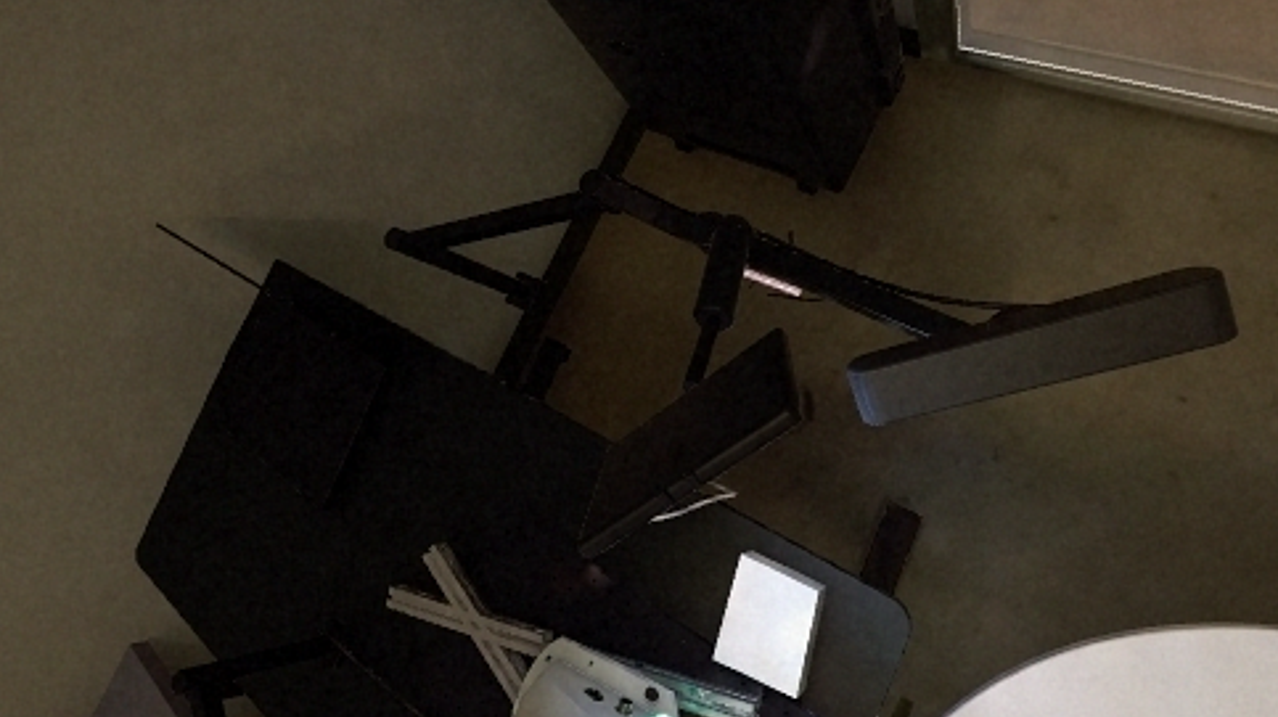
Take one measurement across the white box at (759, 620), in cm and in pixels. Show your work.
Actual span ≈ 9.2 cm
Edge pixels: (725, 611), (814, 635)
Apparent span = √((814 - 725)² + (635 - 611)²) = 92 px
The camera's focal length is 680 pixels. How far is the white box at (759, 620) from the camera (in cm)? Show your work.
Depth = focal length × actual span / apparent span = 680 × 9.2 / 92 = 68.0 cm
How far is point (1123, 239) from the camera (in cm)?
141.8
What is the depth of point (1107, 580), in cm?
129.1
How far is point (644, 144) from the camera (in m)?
2.002
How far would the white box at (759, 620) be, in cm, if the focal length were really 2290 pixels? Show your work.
Depth = focal length × actual span / apparent span = 2290 × 9.2 / 92 = 229.0 cm
